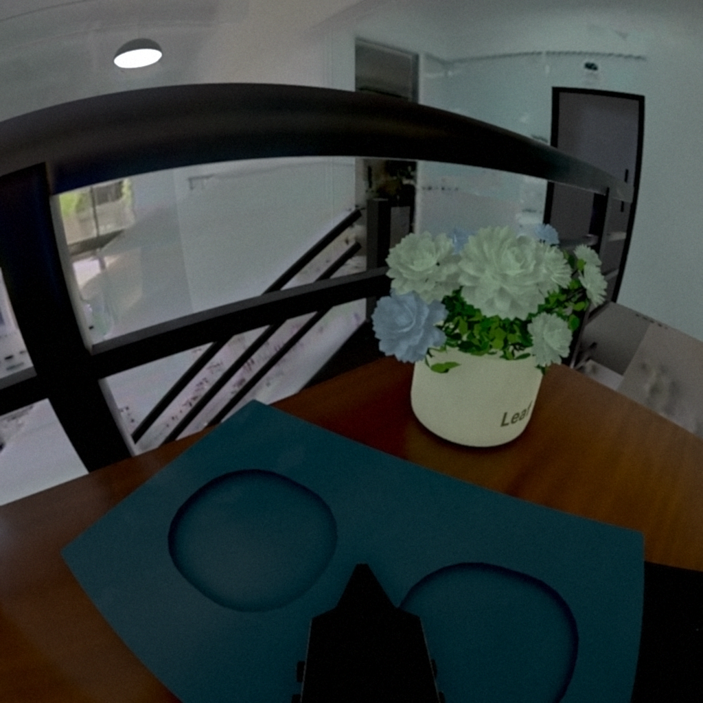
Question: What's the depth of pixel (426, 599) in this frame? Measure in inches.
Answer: 4.3

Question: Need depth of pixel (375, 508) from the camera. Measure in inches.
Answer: 5.8

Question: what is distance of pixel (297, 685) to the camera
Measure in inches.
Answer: 3.1

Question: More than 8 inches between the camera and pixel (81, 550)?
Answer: No

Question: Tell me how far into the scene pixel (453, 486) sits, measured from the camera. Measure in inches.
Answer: 6.2

